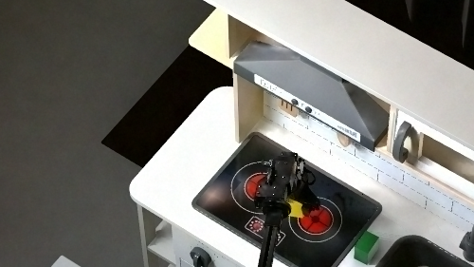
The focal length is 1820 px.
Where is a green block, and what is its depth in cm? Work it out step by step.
Location: (366, 244)
Endpoints: (358, 260), (374, 234)
Span in pixels = √((374 - 358)² + (260 - 234)²) = 31 px
Actual span ≈ 5.2 cm
Depth = focal length × actual span / span in pixels = 1820 × 5.2 / 31 = 305.3 cm
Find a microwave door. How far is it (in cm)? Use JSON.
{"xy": [425, 144], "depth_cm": 280.4}
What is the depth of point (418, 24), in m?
4.006
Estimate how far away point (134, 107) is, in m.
3.894
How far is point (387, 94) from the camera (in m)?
2.754
